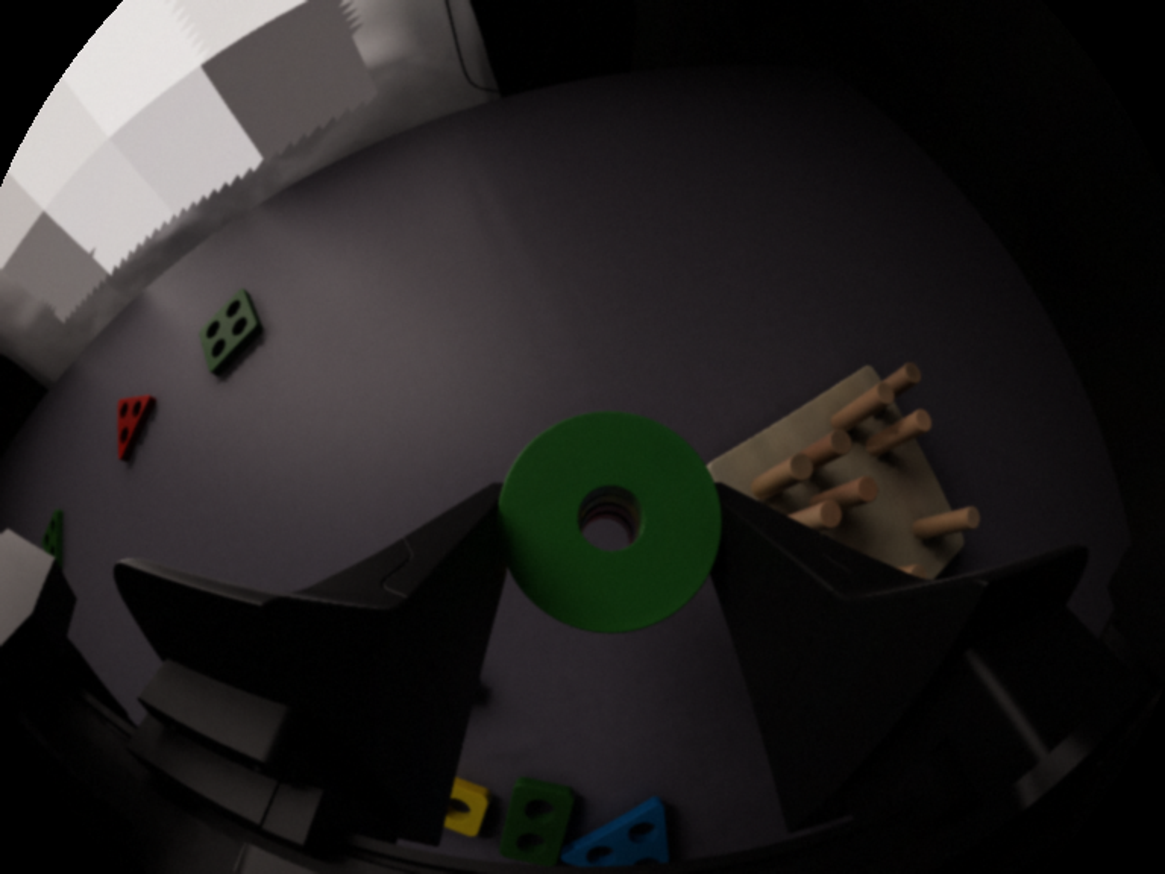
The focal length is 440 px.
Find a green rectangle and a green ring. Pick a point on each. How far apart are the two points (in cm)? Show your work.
Green rectangle: at (560, 815), depth ≈ 13.3 cm
Green ring: at (662, 468), depth ≈ 8.6 cm
Gap across the image ≈ 15.3 cm
Depth gap = 13.3 − 8.6 = 4.7 cm
Straight-line distance = √(gap across the image² + depth gap²) = √(15.3² + 4.7²) = 16.0 cm
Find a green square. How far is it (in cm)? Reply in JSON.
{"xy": [217, 364], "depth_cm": 19.6}
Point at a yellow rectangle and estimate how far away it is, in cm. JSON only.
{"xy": [469, 827], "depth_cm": 13.1}
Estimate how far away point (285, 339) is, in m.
0.21
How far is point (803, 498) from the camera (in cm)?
16.7
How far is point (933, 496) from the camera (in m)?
0.17
